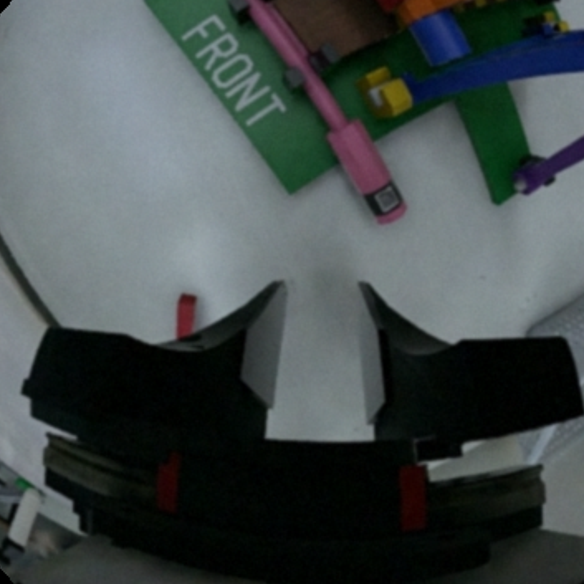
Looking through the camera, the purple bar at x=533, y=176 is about 0.140 m away.
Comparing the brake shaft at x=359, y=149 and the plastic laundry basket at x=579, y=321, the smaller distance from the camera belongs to the brake shaft.
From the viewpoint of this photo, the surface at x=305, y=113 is 0.145 m away.
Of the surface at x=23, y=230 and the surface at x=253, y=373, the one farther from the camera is the surface at x=23, y=230.
